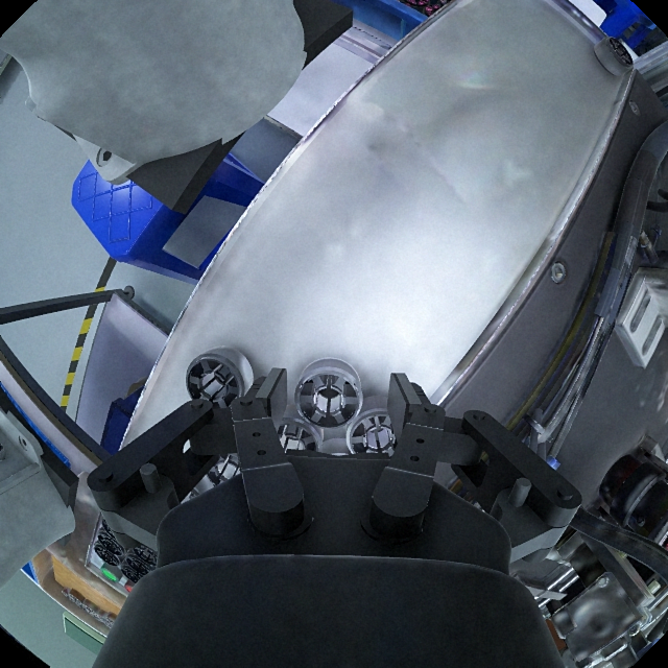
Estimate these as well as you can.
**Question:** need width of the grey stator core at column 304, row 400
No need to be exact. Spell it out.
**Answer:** four centimetres

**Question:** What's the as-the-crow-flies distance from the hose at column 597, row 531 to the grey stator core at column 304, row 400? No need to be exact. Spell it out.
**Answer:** fifteen centimetres

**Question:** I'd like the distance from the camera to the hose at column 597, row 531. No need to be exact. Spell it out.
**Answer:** seven centimetres

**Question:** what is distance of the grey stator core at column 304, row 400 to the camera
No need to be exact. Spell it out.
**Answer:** sixteen centimetres

